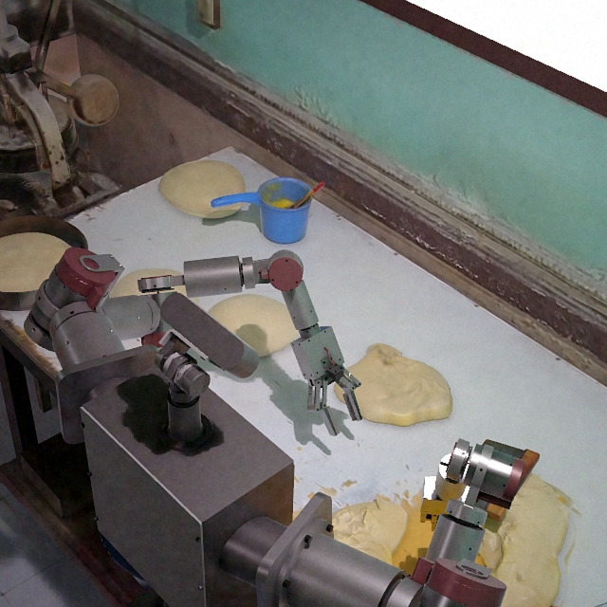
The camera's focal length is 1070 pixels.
camera proximity point (152, 186) vs point (550, 105) = point (550, 105)
the blue cup at (277, 221) depth value (m) = 2.73
point (417, 50) distance from viewpoint (m) = 2.45
depth to point (231, 272) (m) = 2.04
point (239, 196) distance to camera (m) = 2.72
distance from point (487, 370) to point (417, 50) (m) = 0.75
point (27, 412) depth from viewpoint (m) = 2.98
point (487, 370) camera depth (m) = 2.44
